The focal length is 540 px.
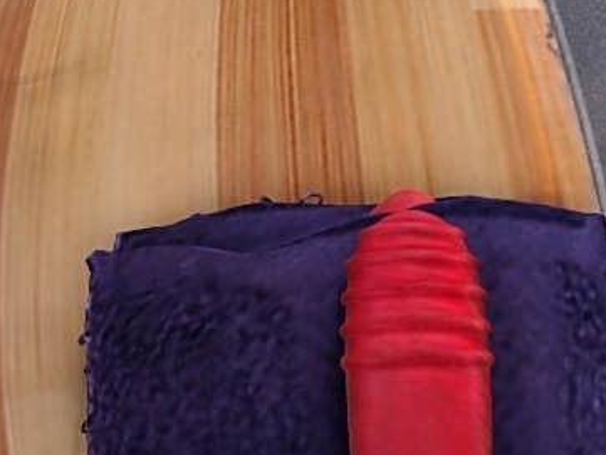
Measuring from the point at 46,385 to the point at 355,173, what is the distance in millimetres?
83

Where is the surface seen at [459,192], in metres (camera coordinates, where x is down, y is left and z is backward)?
(-0.008, -0.031, -0.107)

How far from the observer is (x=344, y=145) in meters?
0.114

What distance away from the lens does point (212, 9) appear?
5.14 inches

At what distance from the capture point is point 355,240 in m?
0.088

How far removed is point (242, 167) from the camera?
116 mm

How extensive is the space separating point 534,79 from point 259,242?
7.1cm

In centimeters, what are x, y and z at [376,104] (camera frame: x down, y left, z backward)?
(-2.7, -1.5, -11.5)

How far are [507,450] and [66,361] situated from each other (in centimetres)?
9.4

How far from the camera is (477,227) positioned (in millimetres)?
86

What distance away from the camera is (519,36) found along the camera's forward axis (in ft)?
0.378

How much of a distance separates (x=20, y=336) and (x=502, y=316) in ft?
0.347

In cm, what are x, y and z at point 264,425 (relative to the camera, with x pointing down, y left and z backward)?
(3.3, 0.7, -8.6)

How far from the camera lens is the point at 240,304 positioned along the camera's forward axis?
89mm

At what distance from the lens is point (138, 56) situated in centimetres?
13.0

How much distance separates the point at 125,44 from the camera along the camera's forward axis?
13.2 cm
